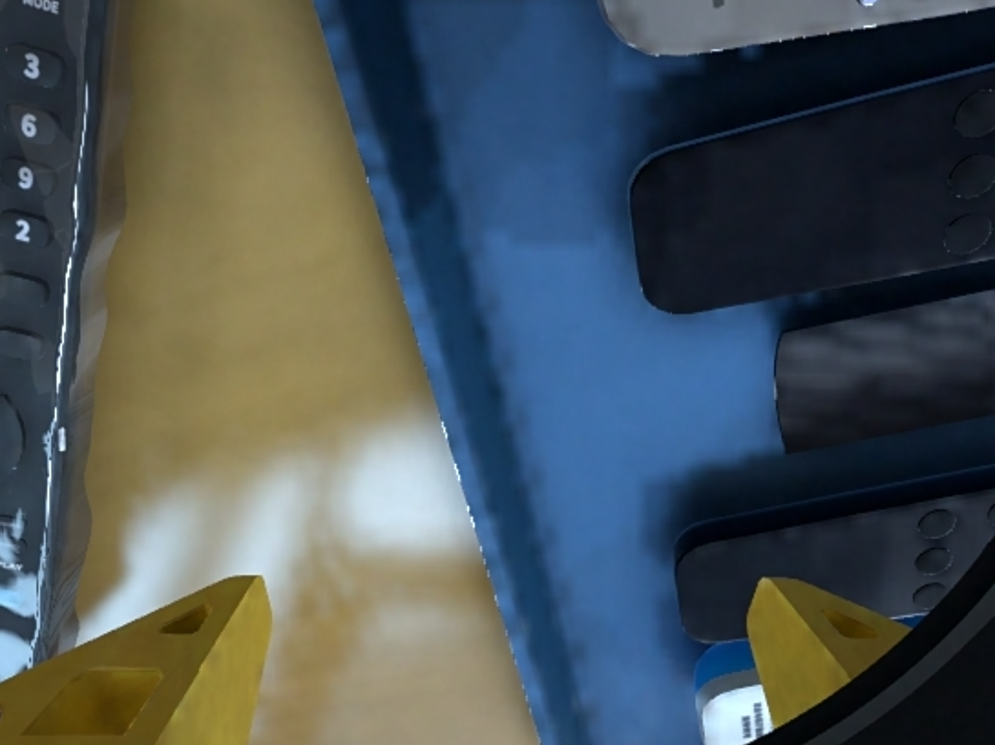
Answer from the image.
If I wanted my jaws lined up with the black battery cover at (893, 389), how far would I slide sideways?
1) left: 100 millimeters 2) right: 100 millimeters
2)
how far sideways is the point at (767, 249) from the tool tip
1) right: 54 millimeters 2) left: 54 millimeters
1)
I need to center on the point at (680, 196). Shift left or right?
1) left 2) right
2)
Relative to the claw's center line in the wrist camera, how far up or down is the point at (680, 196)?
1) down: 47 millimeters 2) up: 47 millimeters
2)
How far in front of the tool tip does the black battery cover at (893, 389) sit along the gripper's pointing direction, ignoring sideways offset?
1) 17 millimeters 2) 32 millimeters 3) 119 millimeters 4) 62 millimeters
4)
From the tips of the fingers, how far forward along the approach axis is the point at (680, 196)?
1) 98 millimeters 2) 183 millimeters 3) 341 millimeters 4) 53 millimeters
4)
